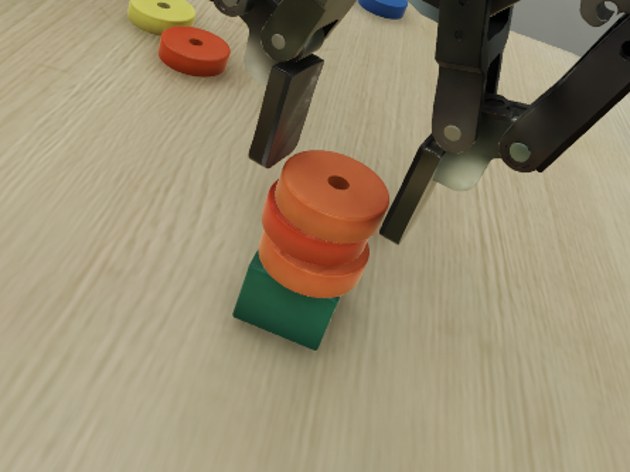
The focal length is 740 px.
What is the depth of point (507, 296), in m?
0.314
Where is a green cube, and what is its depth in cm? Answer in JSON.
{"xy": [273, 298], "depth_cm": 24.6}
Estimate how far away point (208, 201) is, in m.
0.301
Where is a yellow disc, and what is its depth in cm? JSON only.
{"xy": [146, 9], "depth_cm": 40.0}
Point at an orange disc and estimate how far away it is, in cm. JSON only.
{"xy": [348, 207], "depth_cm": 23.0}
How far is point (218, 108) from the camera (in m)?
0.362
